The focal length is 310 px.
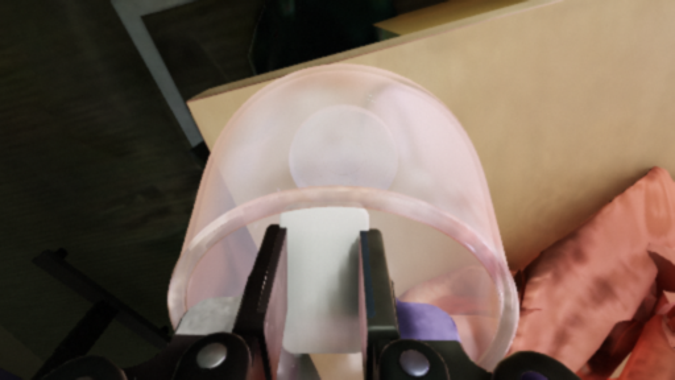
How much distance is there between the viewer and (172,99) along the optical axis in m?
0.909

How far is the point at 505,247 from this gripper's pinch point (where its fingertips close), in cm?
13.7

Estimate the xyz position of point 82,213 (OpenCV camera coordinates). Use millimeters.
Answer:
(-917, 83, 1116)

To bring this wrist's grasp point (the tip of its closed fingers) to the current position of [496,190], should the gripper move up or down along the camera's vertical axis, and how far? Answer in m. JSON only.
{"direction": "up", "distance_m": 0.021}

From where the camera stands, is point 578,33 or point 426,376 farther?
point 578,33

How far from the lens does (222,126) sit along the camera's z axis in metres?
0.152

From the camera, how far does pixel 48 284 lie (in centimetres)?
129.9

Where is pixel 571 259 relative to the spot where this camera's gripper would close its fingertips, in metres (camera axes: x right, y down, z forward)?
(0.107, 0.009, 0.039)

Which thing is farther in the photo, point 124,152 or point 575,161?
point 124,152

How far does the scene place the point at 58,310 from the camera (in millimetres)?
1379

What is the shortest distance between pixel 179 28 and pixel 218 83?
0.159 m

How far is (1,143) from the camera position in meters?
0.989

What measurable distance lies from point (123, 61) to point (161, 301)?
97.5 centimetres

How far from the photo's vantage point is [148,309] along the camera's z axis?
136.2 cm

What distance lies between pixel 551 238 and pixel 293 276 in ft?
0.542

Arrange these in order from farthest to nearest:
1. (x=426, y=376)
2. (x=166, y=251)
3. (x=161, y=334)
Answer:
(x=161, y=334), (x=166, y=251), (x=426, y=376)

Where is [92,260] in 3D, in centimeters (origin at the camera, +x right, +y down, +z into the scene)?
(-96.8, 27.9, 122.8)

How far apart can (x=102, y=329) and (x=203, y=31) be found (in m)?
1.131

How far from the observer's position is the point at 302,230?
90mm

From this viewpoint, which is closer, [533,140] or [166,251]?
[533,140]

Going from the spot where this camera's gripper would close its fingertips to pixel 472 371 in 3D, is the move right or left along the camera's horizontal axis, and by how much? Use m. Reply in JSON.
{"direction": "right", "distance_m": 0.028}

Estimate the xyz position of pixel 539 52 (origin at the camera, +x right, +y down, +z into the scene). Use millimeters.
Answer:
(87, -59, 133)

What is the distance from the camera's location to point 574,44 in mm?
131

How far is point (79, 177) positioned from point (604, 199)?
1339 mm

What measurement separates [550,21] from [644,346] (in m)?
0.141

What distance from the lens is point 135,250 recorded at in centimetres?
119.6

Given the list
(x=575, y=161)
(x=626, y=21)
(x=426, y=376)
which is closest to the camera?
(x=426, y=376)
